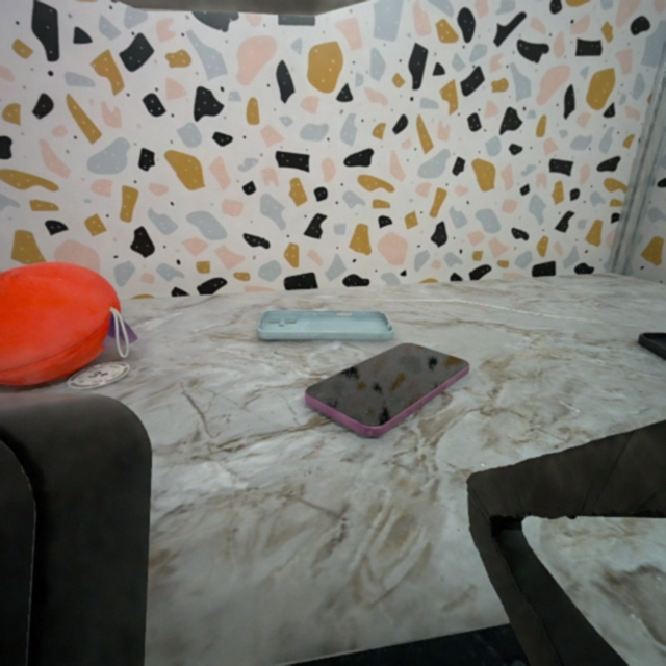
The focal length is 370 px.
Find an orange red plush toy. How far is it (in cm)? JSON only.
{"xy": [46, 325], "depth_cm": 28.2}
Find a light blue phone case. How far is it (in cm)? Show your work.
Pixel: (373, 326)
Opposite edges: (257, 325), (392, 325)
Span in the image = 392 - 257 = 135 px
Physical span: about 15.7 cm
Distance from the camera = focal length * physical span / span in the image = 370 * 15.7 / 135 = 43.0 cm
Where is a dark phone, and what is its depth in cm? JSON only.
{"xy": [402, 385], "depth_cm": 29.0}
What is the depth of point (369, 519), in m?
0.18
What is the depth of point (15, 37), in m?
0.45
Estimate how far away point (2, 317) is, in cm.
27.2
